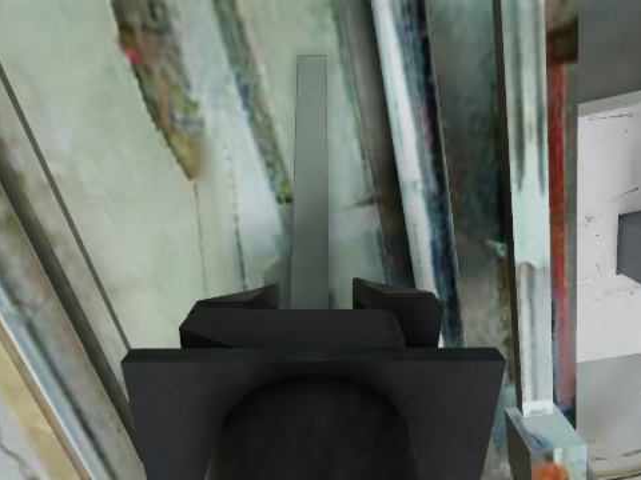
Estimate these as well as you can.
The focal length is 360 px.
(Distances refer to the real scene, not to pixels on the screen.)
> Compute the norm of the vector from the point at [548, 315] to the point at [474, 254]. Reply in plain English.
Approximately 6.1 centimetres.
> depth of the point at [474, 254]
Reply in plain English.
22.6 centimetres from the camera.
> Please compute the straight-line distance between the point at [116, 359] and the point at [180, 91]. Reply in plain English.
Close to 18.9 centimetres.
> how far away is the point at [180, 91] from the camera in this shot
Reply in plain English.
Estimated at 20.0 centimetres.
